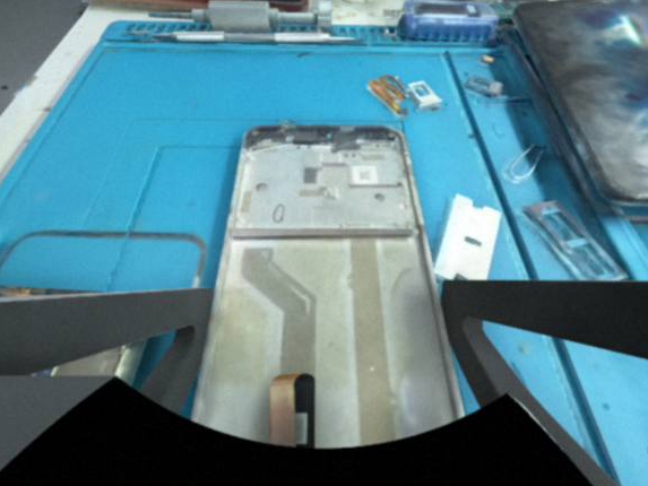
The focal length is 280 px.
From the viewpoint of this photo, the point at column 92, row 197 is 12 centimeters away.
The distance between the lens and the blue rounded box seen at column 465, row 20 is 16 centimeters.
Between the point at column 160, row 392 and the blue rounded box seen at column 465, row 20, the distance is 23 centimeters.
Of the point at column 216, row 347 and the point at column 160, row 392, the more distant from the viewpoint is the point at column 216, row 347.
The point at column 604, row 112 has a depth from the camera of 12 centimeters.
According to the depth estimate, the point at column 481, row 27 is 17 centimeters from the camera.
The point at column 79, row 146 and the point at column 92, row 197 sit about 4 centimeters from each other.
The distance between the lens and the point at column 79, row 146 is 13 centimeters.
